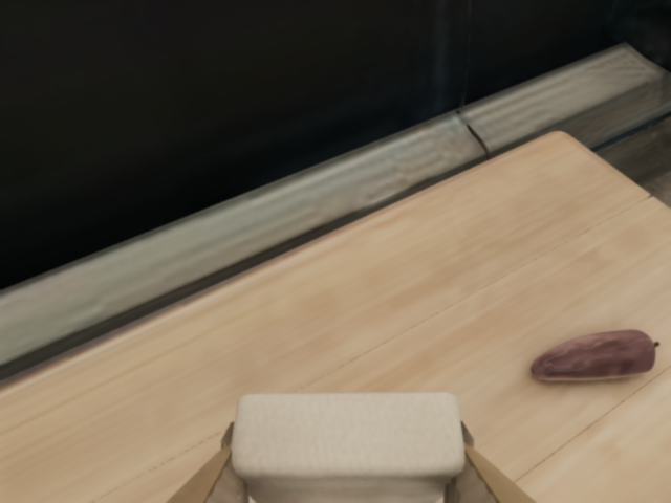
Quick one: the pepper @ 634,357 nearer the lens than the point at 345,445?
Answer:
nope
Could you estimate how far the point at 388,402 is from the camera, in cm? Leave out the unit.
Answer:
13.4
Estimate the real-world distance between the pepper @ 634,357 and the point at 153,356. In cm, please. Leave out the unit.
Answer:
43.2
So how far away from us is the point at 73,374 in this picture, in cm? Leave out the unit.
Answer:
40.9
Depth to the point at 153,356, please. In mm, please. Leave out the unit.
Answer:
417
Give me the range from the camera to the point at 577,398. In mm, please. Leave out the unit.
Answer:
385
